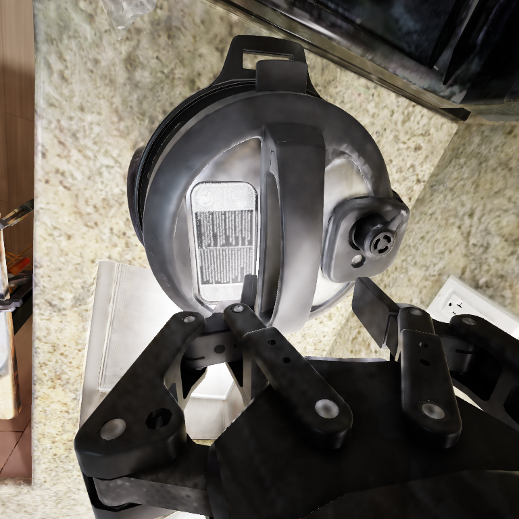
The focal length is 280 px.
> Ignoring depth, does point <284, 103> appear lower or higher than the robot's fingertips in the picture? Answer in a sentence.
Point <284, 103> is higher in the picture.
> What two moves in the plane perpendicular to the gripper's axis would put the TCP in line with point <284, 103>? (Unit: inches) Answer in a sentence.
Go 0.4 inches left and 4.2 inches up.
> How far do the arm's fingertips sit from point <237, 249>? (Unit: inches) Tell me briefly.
Something like 3.1 inches.
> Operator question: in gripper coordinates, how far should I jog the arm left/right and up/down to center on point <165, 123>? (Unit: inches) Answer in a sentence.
It's 4.0 inches left and 3.9 inches up.
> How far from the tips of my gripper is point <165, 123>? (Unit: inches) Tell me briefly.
Around 6.8 inches to point <165, 123>.
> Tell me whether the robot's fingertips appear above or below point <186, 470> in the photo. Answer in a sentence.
The robot's fingertips appear above point <186, 470> in the photo.
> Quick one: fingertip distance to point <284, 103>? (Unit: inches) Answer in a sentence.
I estimate 4.9 inches.
